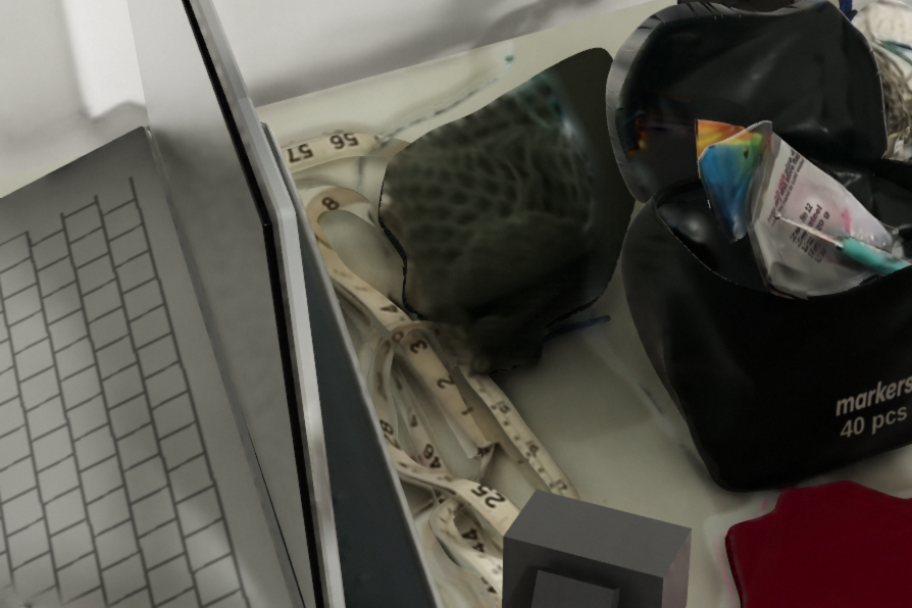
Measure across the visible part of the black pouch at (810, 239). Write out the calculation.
True size ≈ 22.0 cm
Edge pixels: (726, 7), (888, 451)
Size in pixels = √((888 - 726)² + (451 - 7)²) = 473 px
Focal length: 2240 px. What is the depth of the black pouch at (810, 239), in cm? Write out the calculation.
Depth = focal length · true size / size in pixels = 2240 · 22.0 / 473 = 104.2 cm
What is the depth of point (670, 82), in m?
1.040
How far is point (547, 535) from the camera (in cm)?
55.6
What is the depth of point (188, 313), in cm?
96.0
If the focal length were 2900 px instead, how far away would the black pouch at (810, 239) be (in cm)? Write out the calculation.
Depth = focal length · true size / size in pixels = 2900 · 22.0 / 473 = 134.9 cm
